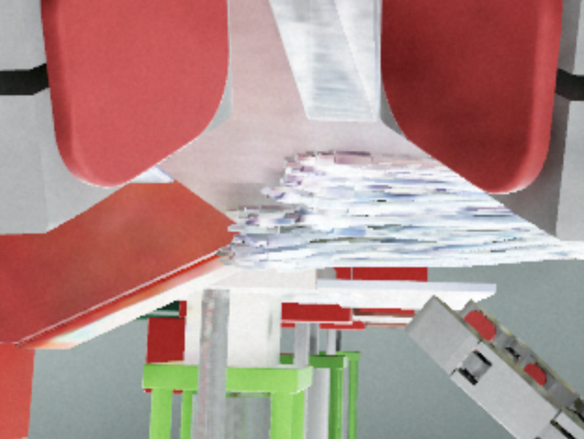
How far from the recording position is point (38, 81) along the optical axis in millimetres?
104

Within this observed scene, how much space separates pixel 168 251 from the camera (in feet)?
3.669

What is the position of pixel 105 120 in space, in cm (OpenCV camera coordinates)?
(-2.0, -1.1, 10.7)

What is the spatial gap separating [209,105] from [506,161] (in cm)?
3.9

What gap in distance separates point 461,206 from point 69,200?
1.074 ft

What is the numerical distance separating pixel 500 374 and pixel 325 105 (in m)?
0.540

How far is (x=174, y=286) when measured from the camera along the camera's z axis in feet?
3.903

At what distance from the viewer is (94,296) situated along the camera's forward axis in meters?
1.124

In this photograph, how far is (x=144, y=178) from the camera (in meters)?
0.424

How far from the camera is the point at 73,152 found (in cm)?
10.5

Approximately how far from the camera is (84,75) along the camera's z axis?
0.337ft

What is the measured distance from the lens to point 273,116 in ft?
1.000

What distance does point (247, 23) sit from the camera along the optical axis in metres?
0.214

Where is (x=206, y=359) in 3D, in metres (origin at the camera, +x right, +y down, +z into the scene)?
(-0.113, 0.184, 1.344)

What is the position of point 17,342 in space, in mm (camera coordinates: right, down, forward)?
(-306, 137, 1142)

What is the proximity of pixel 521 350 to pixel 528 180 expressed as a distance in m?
0.774
